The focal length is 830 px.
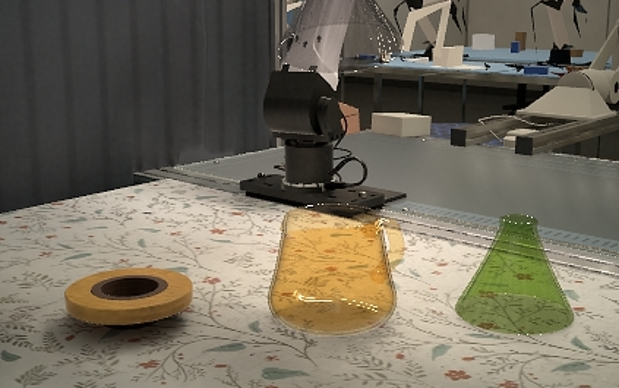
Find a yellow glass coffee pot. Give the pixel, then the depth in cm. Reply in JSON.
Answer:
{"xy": [331, 280], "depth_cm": 62.3}

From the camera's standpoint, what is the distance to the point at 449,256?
839 mm

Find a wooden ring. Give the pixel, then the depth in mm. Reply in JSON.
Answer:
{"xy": [120, 289], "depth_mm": 693}

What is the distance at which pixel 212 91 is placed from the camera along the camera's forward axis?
1.346 metres

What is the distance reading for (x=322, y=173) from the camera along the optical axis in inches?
41.17

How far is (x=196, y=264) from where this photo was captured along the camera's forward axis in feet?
2.689

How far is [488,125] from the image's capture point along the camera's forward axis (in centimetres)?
149.2

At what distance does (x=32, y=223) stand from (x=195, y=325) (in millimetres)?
381

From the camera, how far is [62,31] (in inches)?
44.18

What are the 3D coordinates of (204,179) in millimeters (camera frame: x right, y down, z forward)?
(-155, -22, 1229)

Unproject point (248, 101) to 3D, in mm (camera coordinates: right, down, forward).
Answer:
(-104, -156, 1410)

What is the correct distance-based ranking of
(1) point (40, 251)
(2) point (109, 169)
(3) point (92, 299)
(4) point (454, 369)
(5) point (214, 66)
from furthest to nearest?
(5) point (214, 66) → (2) point (109, 169) → (1) point (40, 251) → (3) point (92, 299) → (4) point (454, 369)

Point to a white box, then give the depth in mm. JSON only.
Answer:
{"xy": [384, 120], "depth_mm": 1565}

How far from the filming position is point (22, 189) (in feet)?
3.686

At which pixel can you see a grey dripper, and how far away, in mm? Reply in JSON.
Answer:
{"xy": [337, 9], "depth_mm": 671}

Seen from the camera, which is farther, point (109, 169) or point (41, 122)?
point (109, 169)

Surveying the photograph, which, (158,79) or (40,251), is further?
(158,79)

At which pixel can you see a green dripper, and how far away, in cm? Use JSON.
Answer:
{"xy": [507, 270], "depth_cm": 65.7}

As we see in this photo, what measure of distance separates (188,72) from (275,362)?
2.570 ft

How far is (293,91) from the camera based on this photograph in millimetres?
1011

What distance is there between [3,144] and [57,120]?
83 mm

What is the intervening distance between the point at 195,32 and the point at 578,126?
0.696 meters
